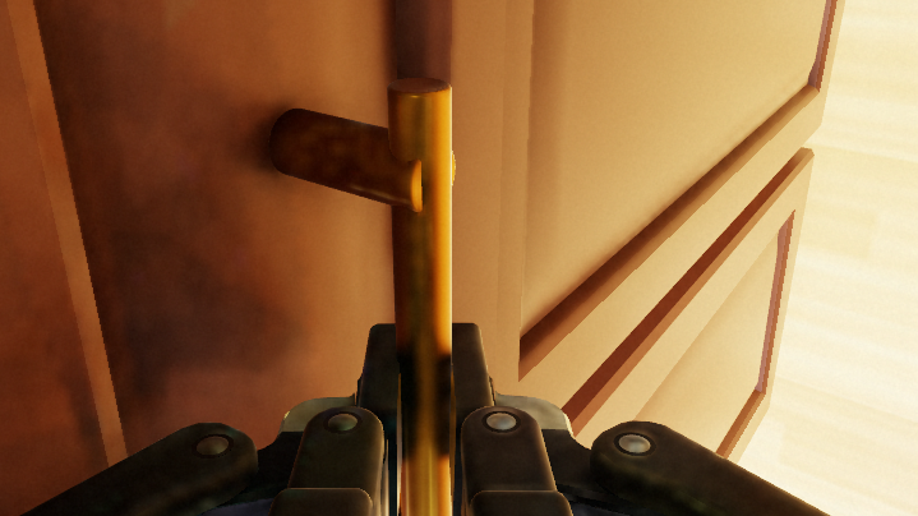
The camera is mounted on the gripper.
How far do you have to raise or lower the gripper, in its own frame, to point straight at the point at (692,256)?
down 8.0cm
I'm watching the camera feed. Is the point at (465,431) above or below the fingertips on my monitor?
below
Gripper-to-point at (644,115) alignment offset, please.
right 9.6cm, then up 1.6cm
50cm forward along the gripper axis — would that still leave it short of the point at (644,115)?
no
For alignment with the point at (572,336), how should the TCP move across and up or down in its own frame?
right 6.2cm, then down 7.1cm
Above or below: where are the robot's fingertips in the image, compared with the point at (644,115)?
below
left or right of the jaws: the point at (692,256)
right
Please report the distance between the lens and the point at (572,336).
roughly 34.8cm
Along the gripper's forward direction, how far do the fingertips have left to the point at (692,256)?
roughly 29.6cm
